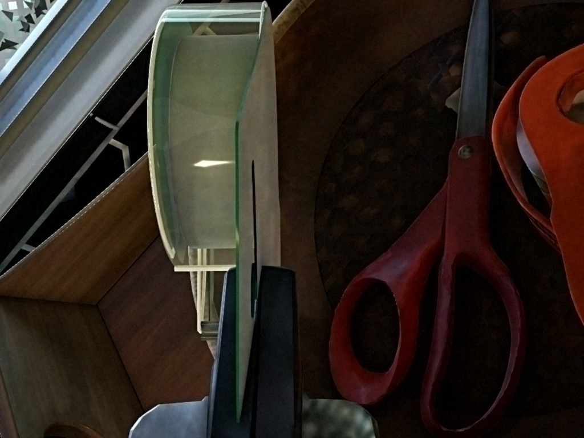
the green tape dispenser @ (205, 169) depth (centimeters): 12.3
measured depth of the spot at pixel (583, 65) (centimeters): 19.7
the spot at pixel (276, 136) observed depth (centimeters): 17.3
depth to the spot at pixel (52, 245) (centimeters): 35.6
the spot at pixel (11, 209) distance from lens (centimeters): 45.2
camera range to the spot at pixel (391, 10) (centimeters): 31.7
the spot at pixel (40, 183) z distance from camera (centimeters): 45.0
